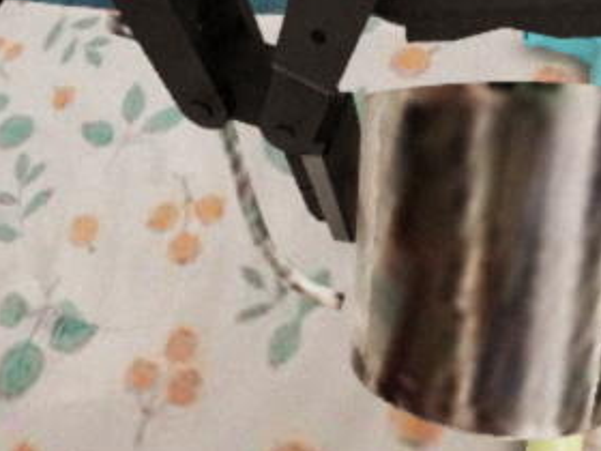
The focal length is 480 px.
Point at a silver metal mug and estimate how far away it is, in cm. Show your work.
Position in the image: (550, 293)
Edges: (503, 439), (521, 81)
Size in pixels = √((521 - 503)² + (439 - 81)²) = 358 px
Physical size ≈ 7.3 cm
Distance = focal length · physical size / size in pixels = 480 · 7.3 / 358 = 9.8 cm
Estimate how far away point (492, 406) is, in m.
0.103
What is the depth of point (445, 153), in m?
0.097
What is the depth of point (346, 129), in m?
0.118
